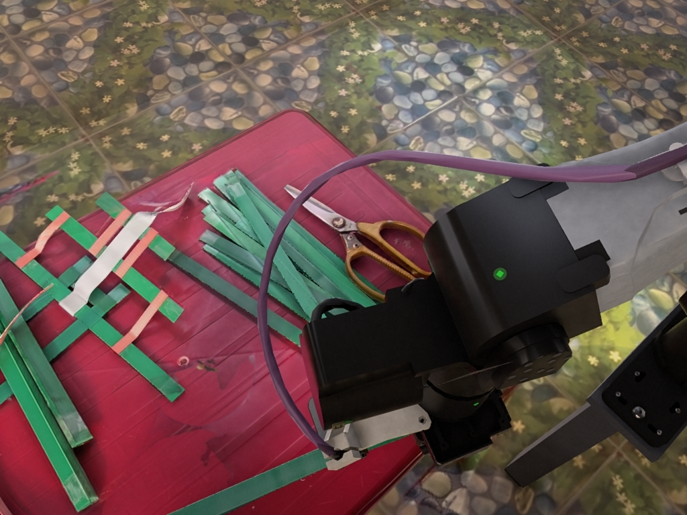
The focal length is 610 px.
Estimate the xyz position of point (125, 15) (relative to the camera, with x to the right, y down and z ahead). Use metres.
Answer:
(-0.572, -0.633, 1.588)

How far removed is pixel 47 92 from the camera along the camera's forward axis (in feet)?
4.68

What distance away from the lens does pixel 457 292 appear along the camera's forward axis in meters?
0.29

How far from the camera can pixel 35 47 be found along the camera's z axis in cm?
150.0

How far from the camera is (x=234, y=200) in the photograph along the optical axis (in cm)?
69.1

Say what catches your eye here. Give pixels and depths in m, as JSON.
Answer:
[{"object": "green strip", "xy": [222, 506], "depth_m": 0.474}, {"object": "scissors", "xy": [359, 250], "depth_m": 0.663}]

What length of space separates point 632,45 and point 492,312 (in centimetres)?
172.3

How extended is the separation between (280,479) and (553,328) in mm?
296

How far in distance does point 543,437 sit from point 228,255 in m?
0.58

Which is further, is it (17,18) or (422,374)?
(17,18)

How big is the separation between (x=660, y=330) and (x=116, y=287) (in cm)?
57.0

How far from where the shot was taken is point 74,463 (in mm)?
531

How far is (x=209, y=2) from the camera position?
1644mm

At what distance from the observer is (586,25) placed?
1729 millimetres

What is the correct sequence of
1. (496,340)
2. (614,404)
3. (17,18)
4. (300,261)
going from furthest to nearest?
(17,18), (300,261), (614,404), (496,340)

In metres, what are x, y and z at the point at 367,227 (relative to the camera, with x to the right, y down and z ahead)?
(0.027, -0.033, 0.680)

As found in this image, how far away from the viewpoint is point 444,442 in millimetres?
412

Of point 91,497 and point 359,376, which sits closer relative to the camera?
point 359,376
